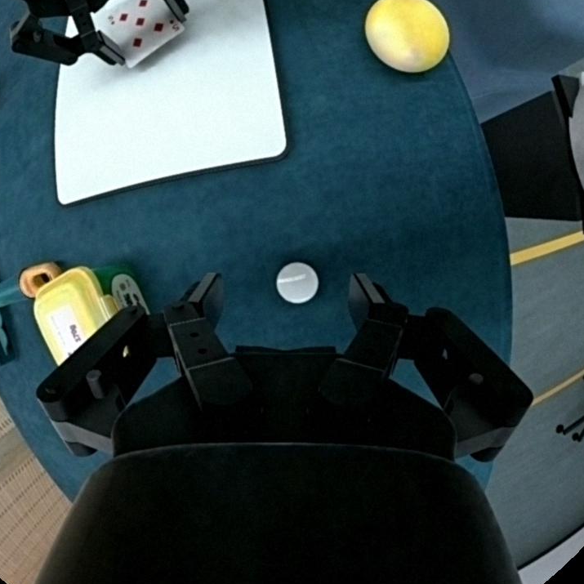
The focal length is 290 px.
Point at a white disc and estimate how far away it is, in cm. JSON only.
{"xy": [299, 285], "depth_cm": 20.7}
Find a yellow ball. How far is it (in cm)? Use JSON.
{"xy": [400, 29], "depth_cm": 13.7}
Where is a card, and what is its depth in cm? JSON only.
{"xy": [137, 14], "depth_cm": 17.8}
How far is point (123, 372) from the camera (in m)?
0.086
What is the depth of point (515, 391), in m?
0.052
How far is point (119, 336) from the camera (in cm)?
8.6
